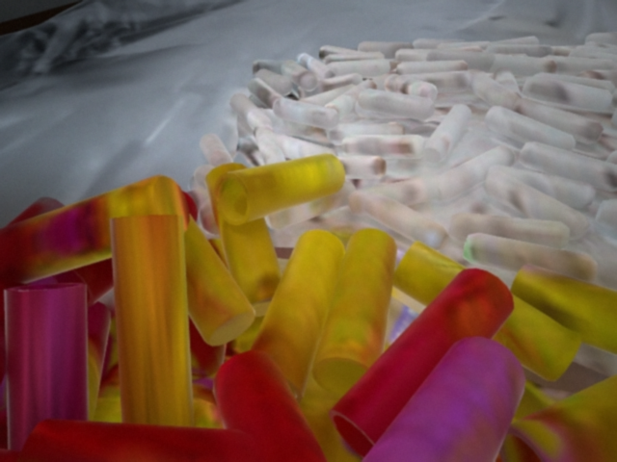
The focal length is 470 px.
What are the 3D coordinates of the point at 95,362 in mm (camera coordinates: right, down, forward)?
(-52, 32, 113)

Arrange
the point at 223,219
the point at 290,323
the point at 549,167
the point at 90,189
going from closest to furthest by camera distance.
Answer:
the point at 290,323
the point at 223,219
the point at 549,167
the point at 90,189

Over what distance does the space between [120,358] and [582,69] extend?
9.16 inches

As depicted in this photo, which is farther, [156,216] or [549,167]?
[549,167]

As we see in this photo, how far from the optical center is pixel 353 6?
0.342m

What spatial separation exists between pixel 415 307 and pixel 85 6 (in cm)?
29.3

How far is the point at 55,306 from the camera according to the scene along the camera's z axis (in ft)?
0.289

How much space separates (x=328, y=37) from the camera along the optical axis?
29.8 centimetres

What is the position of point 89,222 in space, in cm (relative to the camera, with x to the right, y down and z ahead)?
(-4.6, -0.2, 9.7)

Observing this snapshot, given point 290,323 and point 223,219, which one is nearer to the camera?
point 290,323

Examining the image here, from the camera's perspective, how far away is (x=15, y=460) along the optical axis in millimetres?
79

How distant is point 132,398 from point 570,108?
199 millimetres

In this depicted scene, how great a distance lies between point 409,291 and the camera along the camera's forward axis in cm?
12.0

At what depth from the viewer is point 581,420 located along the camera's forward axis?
0.071 meters

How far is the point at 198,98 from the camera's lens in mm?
237

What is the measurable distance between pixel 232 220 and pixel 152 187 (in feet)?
0.111

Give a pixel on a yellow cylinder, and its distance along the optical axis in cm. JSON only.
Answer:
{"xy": [368, 279], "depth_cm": 11.1}

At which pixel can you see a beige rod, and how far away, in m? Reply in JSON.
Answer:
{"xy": [294, 73], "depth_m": 0.227}

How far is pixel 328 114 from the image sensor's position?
0.185m
